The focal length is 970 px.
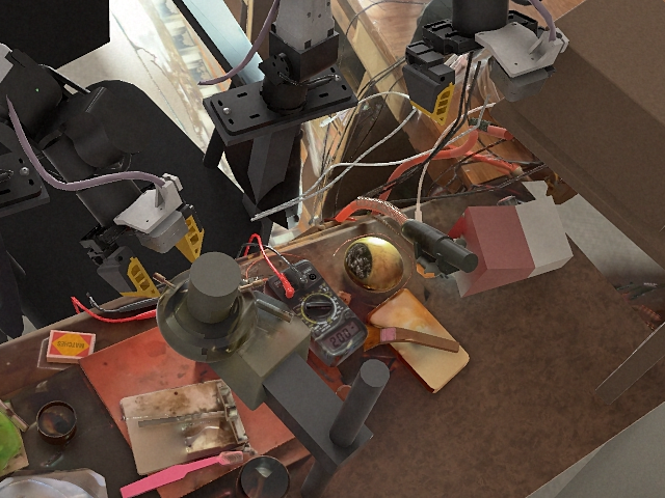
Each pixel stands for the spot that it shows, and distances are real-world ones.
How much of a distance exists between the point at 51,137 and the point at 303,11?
37.1 centimetres

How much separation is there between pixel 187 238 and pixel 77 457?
26.7 centimetres

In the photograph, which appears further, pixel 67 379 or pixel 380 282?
pixel 380 282

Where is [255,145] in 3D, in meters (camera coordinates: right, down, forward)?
(-0.117, -0.157, 1.477)

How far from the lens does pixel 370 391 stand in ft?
2.72

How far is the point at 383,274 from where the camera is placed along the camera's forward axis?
121.5 centimetres

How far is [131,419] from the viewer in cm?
108.0

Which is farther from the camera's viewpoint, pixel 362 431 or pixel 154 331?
pixel 154 331

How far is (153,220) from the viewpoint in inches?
38.91

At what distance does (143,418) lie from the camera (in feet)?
3.56

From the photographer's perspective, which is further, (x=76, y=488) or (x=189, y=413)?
(x=189, y=413)

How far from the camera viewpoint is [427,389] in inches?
47.04

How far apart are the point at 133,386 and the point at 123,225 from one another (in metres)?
0.20

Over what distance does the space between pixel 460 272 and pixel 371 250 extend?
118 mm

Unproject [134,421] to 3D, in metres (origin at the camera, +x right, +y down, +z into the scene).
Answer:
(-0.220, 0.192, 1.080)

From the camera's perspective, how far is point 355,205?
4.297ft

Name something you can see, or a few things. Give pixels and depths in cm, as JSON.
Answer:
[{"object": "cream orange rounded slab", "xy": [436, 362], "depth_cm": 120.6}, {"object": "red work mat", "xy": [107, 370], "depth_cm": 111.1}, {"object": "dark hot air handle", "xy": [468, 264], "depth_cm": 113.1}, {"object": "red white block", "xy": [514, 256], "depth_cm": 116.7}, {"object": "microscope", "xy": [236, 338], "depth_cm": 96.8}]

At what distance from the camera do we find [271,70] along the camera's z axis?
1.28 m
